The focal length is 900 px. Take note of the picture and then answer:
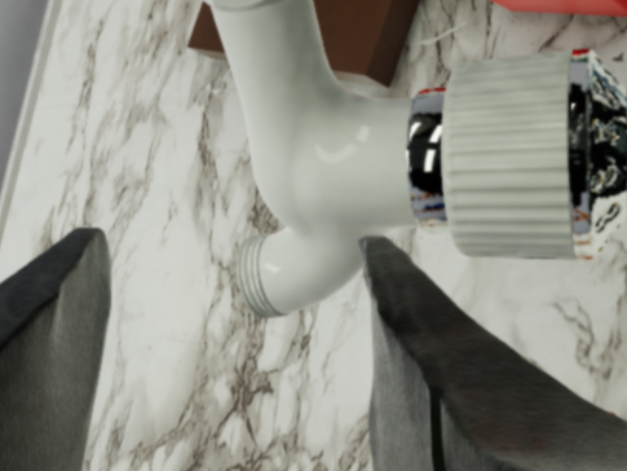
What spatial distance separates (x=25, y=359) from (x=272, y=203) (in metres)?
0.088

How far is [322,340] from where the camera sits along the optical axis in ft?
1.393

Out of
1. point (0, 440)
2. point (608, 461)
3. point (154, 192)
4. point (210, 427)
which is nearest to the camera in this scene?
point (608, 461)

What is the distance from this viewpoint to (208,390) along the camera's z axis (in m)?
0.475

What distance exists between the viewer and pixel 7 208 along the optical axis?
70.3 centimetres

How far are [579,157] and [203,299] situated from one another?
0.366 m

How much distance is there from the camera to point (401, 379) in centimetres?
10.2

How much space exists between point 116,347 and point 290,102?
40.8 cm

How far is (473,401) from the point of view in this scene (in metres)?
0.083

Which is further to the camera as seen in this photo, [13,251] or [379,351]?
[13,251]

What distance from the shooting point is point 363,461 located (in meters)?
0.390

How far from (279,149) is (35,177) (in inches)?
21.43

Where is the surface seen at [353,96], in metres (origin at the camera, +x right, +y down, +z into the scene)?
(0.008, -0.027, 0.174)

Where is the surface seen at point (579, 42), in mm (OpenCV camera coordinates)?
(107, -78, 362)

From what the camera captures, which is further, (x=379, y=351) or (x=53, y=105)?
(x=53, y=105)

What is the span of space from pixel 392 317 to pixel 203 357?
38.7 cm

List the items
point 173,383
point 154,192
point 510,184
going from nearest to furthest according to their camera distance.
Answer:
point 510,184, point 173,383, point 154,192

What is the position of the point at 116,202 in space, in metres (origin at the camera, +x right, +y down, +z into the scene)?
(-0.128, -0.022, 0.584)

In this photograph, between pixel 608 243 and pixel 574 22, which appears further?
pixel 574 22

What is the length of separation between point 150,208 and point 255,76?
0.402 metres

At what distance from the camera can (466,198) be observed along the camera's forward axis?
0.157 meters

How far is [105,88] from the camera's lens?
2.069 ft

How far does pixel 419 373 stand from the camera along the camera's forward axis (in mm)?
93
